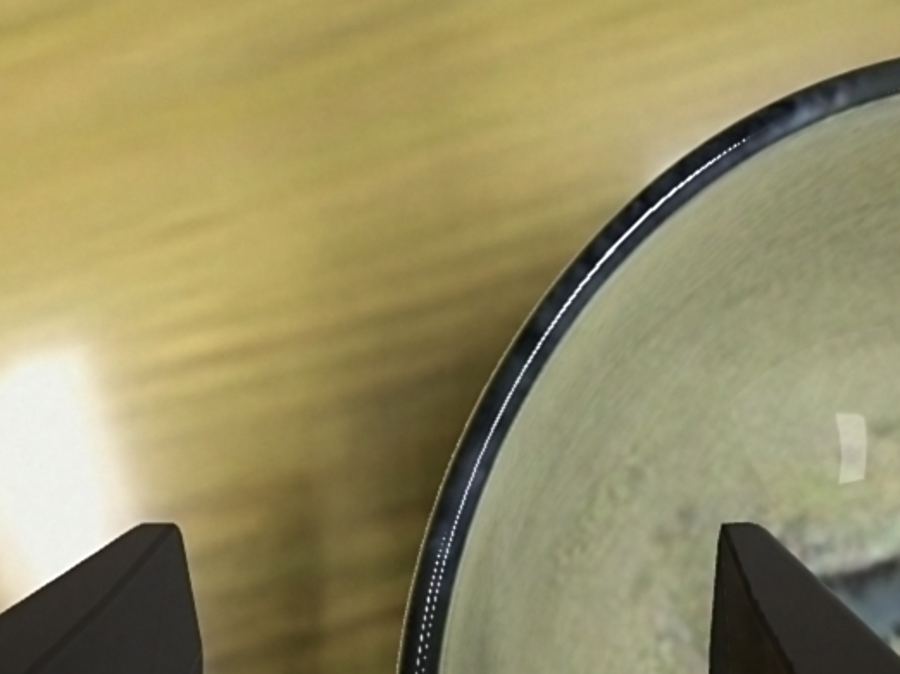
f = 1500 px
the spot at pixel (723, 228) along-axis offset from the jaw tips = 4.1 cm
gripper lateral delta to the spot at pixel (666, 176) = right: 1.6 cm
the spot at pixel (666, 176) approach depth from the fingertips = 2.7 cm
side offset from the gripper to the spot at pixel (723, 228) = right: 2.3 cm
